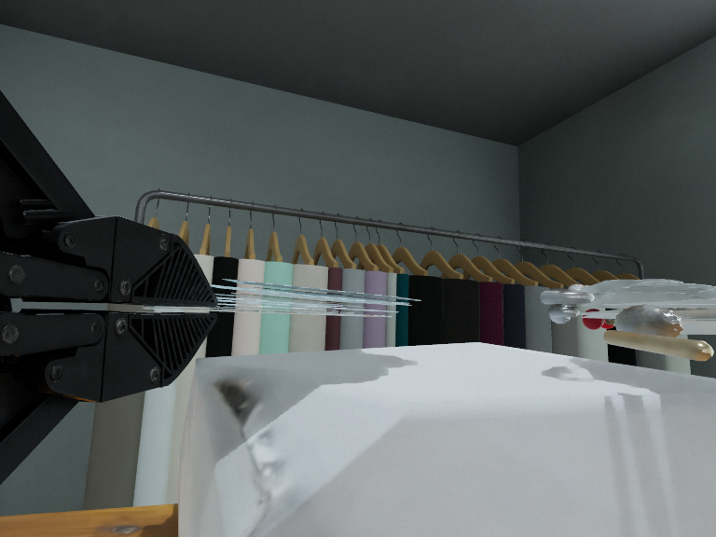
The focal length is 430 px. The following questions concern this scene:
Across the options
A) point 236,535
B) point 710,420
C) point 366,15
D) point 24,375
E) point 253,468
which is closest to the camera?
point 24,375

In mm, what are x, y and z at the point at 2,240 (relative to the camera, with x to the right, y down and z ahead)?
(-85, -7, 103)

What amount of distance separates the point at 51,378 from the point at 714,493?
26.6 centimetres

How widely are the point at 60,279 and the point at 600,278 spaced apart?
6.466ft

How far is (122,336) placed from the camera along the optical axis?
0.407 ft

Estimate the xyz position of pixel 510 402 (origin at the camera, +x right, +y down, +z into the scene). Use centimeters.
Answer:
(6.3, 5.5, 17.8)

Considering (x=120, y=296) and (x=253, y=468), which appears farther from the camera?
(x=253, y=468)

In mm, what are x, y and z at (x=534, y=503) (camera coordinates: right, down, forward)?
(70, 93, 172)

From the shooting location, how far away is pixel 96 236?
0.373 feet

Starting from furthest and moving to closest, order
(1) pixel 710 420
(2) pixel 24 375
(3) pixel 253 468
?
(1) pixel 710 420 > (3) pixel 253 468 > (2) pixel 24 375

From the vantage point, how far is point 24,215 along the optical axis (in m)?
0.10

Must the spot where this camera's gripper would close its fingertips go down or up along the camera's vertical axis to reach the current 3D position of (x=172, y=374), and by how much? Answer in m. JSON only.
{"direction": "down", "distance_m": 0.019}

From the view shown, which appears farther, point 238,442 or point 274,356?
point 274,356

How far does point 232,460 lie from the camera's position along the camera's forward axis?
180 millimetres

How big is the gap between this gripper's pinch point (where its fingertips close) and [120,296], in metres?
0.07

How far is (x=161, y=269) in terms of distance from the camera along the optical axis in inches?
5.74

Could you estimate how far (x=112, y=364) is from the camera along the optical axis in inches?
4.74

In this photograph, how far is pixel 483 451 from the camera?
16.9 cm

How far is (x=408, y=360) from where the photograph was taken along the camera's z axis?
0.30 meters

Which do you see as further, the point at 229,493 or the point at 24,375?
the point at 229,493

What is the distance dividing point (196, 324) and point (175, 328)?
0.62 inches

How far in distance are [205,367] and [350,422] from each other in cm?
12.8

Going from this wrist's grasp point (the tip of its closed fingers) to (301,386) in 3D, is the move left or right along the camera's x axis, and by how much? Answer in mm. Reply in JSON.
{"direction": "right", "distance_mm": 48}

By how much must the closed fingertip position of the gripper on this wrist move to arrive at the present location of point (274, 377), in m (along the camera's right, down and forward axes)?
(0.032, 0.037, 0.031)

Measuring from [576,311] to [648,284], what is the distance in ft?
0.12

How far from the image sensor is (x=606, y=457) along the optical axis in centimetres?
18.6

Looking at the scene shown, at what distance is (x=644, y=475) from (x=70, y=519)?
1.312 feet
